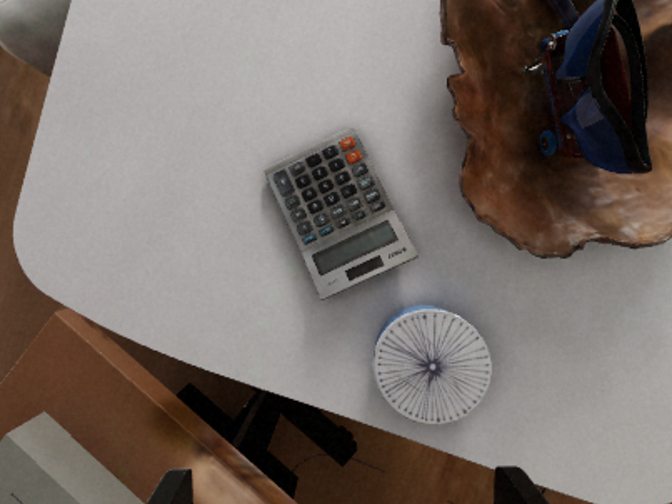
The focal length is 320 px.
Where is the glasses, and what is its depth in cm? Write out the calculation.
Pixel: (611, 144)
Edges: (597, 0), (604, 170)
Size in pixels = √((604 − 597)² + (170 − 0)²) = 170 px
Actual size ≈ 12.0 cm
Depth = focal length × actual size / size in pixels = 320 × 12.0 / 170 = 22.6 cm
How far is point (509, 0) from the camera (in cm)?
28.1
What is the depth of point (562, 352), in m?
0.312
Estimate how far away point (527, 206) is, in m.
0.285
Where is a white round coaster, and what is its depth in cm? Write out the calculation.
Pixel: (421, 372)
Edges: (373, 366), (491, 366)
Size in pixels = 491 − 373 = 118 px
Actual size ≈ 10.2 cm
Depth = focal length × actual size / size in pixels = 320 × 10.2 / 118 = 27.7 cm
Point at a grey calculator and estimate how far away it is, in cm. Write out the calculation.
Pixel: (334, 189)
Edges: (310, 146), (370, 278)
Size in pixels = √((370 − 310)² + (278 − 146)²) = 145 px
Actual size ≈ 13.8 cm
Depth = focal length × actual size / size in pixels = 320 × 13.8 / 145 = 30.5 cm
